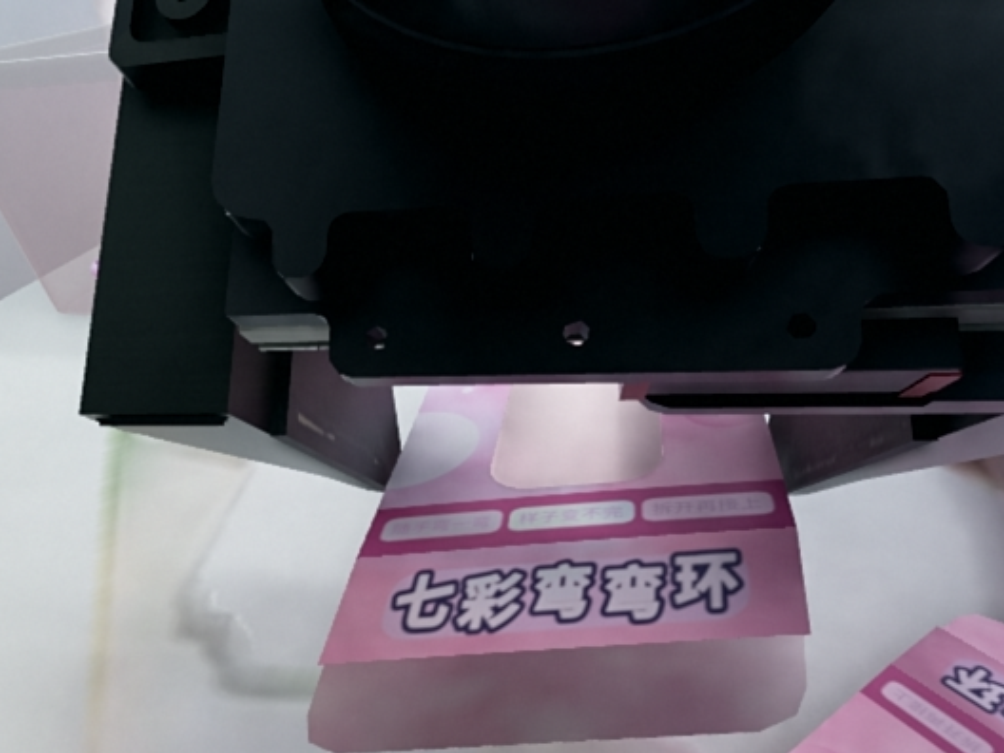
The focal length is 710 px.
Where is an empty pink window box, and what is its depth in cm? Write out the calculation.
Location: (651, 618)
Edge pixels: (350, 572), (800, 548)
Span in the image = sqrt((800 - 350)^2 + (572 - 548)^2) = 451 px
True span: about 7.6 cm
Distance from the camera = focal length * true span / span in the image = 710 * 7.6 / 451 = 12.0 cm
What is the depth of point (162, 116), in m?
0.10
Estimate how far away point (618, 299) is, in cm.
6.8
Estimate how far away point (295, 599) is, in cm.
23.6
